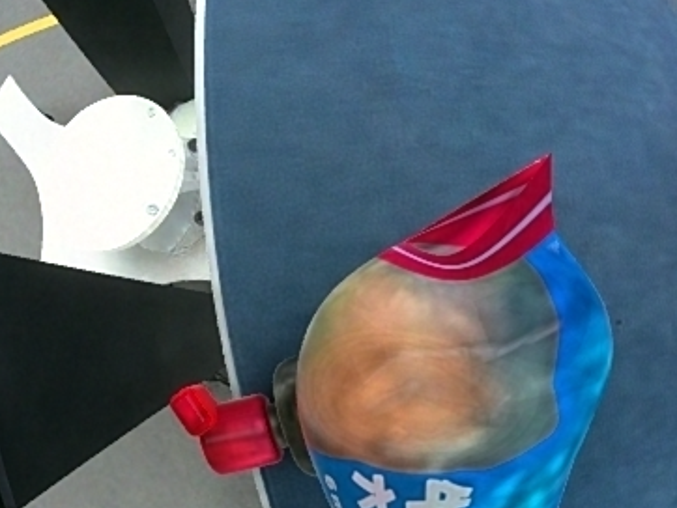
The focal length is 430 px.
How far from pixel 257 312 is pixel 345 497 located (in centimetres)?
9.7

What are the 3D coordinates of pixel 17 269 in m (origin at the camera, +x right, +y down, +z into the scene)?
(-0.198, 0.004, 0.215)

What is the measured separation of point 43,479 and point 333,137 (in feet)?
0.836

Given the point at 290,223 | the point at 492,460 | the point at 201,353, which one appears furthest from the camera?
the point at 201,353

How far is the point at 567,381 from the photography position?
0.302 ft

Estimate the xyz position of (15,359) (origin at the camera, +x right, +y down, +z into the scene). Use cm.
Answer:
(-19.2, 5.4, 19.9)

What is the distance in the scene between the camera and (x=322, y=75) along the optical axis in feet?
0.644

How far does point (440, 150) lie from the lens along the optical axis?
195mm

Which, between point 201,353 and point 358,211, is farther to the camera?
point 201,353

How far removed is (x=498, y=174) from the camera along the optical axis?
19.6 cm

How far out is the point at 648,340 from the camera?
191mm

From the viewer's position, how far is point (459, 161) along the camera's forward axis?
0.195 metres

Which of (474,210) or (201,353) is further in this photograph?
(201,353)

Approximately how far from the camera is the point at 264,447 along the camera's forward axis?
141 millimetres

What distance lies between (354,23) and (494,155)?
3.92 inches

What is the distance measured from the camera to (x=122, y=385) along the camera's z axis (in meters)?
0.342

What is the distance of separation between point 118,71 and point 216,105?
1.864 feet
